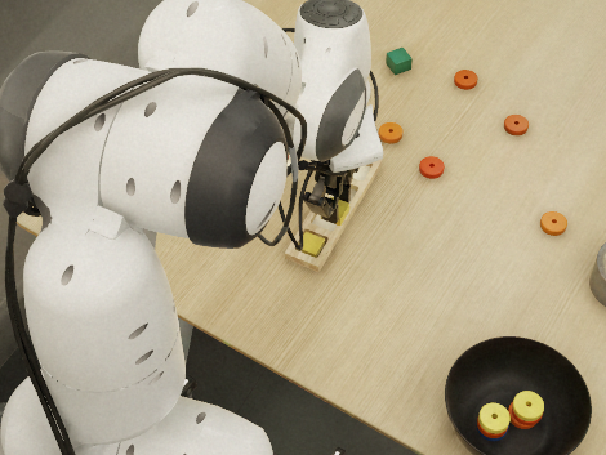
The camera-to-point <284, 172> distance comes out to 2.3 feet.
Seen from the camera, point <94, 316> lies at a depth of 2.2 feet.
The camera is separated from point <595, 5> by 5.6 feet.
